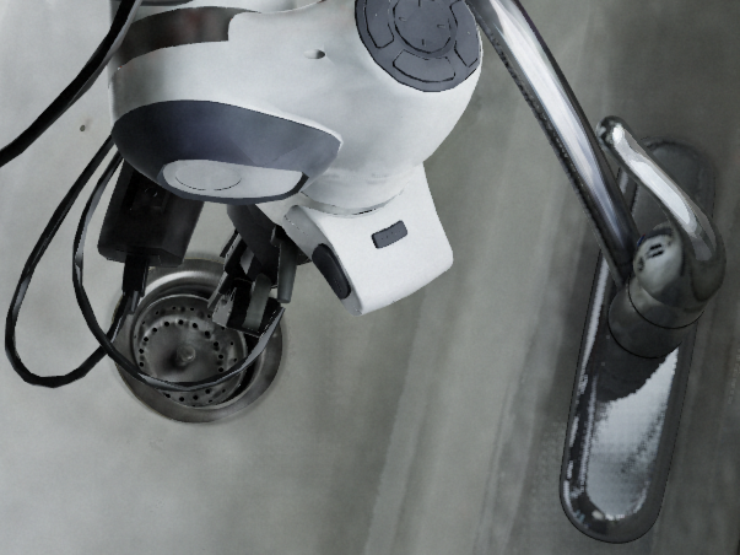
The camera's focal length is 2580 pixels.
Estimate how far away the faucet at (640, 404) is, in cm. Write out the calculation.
True span ≈ 6.3 cm
Opposite edges: (573, 389), (680, 414)
Span in pixels = √((680 − 573)² + (414 − 389)²) = 110 px
Distance from the camera = focal length × true span / span in pixels = 2580 × 6.3 / 110 = 147.8 cm
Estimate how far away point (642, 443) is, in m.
1.44
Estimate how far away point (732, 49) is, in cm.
157.6
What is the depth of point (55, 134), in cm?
170.0
